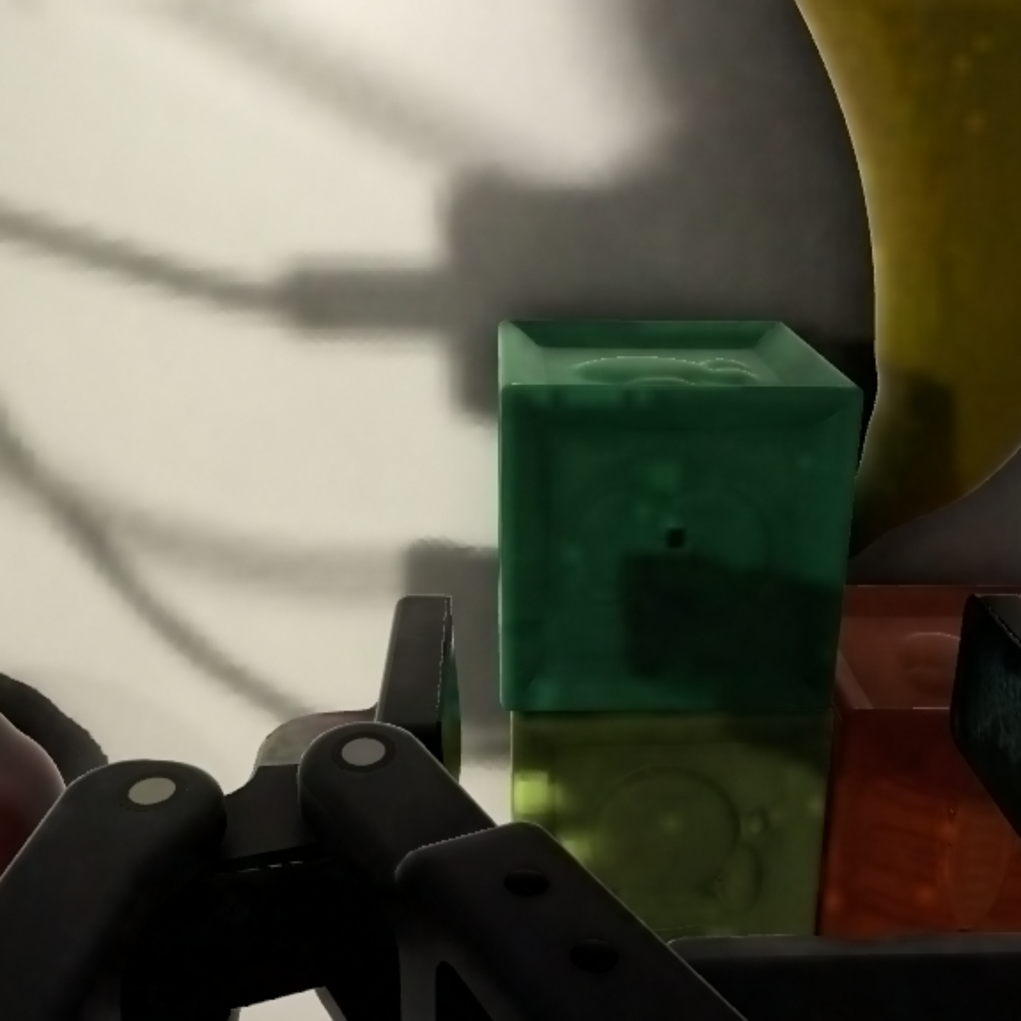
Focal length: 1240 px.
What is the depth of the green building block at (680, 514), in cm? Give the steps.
Real size ≈ 5.4 cm
Edges: (498, 514), (852, 514)
Size in the image = 852 − 498 = 354 px
Distance from the camera = focal length × real size / size in the image = 1240 × 5.4 / 354 = 18.9 cm
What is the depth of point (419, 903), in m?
0.092
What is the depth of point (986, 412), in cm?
20.8
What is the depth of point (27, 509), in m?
0.242
